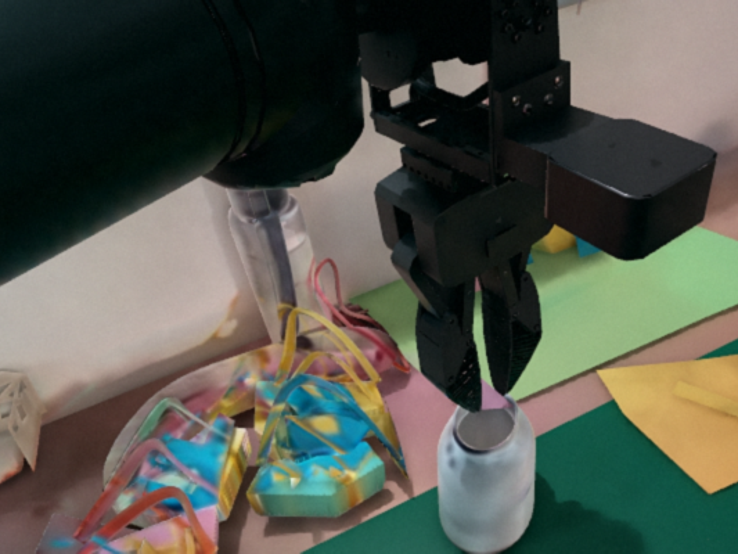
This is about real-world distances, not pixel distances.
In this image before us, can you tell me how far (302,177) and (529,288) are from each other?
19.2 centimetres

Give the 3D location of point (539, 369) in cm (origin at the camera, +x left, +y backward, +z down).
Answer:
(-15.6, -61.5, 8.4)

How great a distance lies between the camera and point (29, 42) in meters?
0.161

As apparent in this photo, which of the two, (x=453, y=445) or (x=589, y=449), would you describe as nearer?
(x=453, y=445)

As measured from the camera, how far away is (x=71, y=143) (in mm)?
166

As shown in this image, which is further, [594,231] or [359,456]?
[359,456]

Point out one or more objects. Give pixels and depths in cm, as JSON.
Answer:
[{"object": "yellow sheet", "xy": [640, 395], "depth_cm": 56.9}, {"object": "beige plastic basket", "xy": [0, 439], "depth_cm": 64.4}]

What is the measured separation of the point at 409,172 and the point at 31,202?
223 millimetres

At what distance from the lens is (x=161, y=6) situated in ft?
0.621

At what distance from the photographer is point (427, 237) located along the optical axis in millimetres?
331

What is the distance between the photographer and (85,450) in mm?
636

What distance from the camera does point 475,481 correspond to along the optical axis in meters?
0.445

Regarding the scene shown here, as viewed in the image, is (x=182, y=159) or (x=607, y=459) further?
(x=607, y=459)

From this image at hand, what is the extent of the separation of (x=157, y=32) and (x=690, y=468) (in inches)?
19.14

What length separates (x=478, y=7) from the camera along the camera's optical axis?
0.838 ft

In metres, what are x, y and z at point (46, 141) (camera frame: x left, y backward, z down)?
(0.077, -0.161, -0.032)

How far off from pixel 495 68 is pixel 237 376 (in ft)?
1.384

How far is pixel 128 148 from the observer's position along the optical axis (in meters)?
0.181
